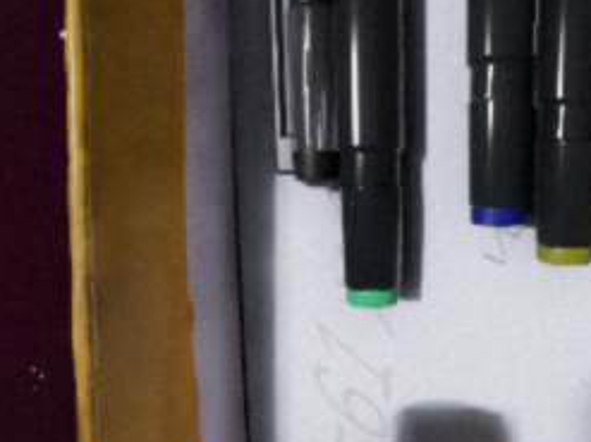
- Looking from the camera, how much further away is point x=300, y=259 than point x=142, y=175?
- Roughly 2.4 centimetres.
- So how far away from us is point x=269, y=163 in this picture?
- Roughly 12.3 centimetres.
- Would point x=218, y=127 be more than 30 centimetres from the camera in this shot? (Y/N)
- N.
